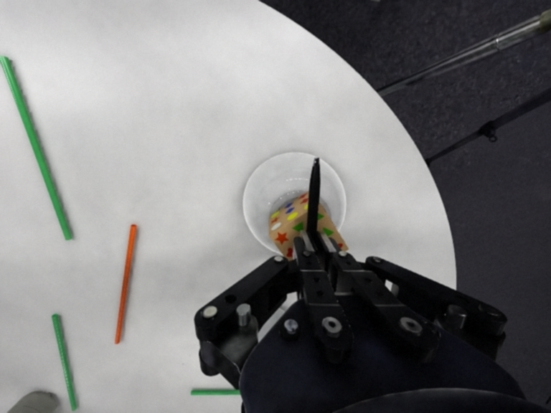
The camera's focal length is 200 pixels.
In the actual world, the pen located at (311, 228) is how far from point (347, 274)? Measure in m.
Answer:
About 0.061 metres.
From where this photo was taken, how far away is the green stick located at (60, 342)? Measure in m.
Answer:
About 0.372 metres.
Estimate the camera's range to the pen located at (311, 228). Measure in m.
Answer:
About 0.158 metres.
